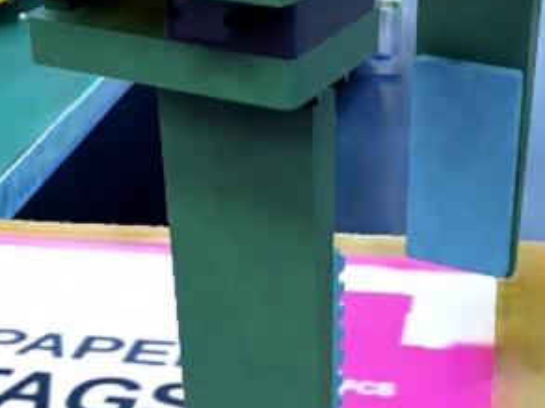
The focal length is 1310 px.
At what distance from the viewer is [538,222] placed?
1.785 m

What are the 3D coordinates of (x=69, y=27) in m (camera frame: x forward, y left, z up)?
(0.160, 0.024, 0.021)

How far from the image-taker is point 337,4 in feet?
0.509

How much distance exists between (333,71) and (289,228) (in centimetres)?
3.1

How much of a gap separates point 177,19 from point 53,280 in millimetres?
263

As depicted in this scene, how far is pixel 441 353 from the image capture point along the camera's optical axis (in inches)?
13.64

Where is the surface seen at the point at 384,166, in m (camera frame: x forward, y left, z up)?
(1.795, -0.154, 0.051)

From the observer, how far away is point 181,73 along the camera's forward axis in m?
0.155

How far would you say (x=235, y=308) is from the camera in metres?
0.192

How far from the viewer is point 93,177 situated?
74.14 inches

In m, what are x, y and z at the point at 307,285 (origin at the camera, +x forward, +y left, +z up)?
(0.184, -0.005, -0.012)

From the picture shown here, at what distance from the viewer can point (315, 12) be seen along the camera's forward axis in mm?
150

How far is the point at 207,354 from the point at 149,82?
56mm

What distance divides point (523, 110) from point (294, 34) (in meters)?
0.124

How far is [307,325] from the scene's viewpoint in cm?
18.7

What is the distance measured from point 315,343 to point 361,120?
159.6cm

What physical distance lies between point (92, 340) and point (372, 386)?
82mm

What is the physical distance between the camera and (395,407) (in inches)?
12.70
